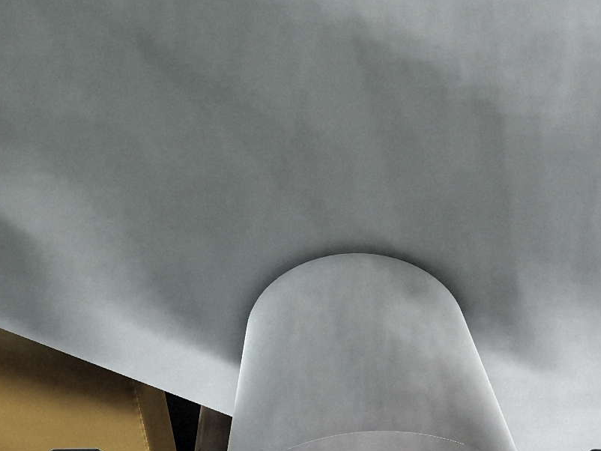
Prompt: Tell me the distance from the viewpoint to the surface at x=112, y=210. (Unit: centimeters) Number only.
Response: 12.3

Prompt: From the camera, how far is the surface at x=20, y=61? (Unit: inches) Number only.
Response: 4.3

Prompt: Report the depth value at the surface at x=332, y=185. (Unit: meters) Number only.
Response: 0.119

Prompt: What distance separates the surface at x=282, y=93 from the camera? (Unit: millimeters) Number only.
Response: 111

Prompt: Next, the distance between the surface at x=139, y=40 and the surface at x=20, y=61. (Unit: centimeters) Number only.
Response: 1.7

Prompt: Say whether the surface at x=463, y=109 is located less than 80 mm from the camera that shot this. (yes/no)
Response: No.

